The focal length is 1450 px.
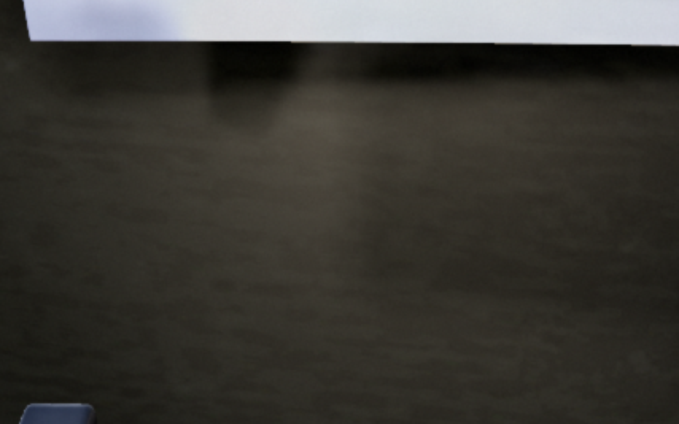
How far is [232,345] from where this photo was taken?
0.755 ft

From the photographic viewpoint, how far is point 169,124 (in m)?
0.212

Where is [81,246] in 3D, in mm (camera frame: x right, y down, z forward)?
(-39, 5, 225)

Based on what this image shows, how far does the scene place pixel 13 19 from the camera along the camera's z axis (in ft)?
0.681

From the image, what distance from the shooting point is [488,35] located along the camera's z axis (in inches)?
7.62

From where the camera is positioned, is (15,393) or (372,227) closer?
(372,227)

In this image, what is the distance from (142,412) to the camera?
0.787ft

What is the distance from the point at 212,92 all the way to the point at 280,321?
0.040 metres

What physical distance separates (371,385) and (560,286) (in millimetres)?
36

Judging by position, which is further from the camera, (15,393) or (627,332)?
(15,393)

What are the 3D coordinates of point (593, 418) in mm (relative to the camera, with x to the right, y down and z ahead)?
(40, 32, 226)

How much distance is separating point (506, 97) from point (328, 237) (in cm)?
3.6

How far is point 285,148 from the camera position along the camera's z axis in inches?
8.29

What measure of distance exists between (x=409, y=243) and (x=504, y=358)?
0.025 m

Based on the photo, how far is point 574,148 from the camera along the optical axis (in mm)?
203

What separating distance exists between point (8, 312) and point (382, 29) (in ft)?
0.265

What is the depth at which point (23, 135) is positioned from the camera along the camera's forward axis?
21.7cm

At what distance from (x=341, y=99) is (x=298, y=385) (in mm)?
52

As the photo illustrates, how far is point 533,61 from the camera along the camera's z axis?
0.197 meters

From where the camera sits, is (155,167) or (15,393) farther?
(15,393)

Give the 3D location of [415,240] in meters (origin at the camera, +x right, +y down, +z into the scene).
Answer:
(0.011, 0.004, 0.215)
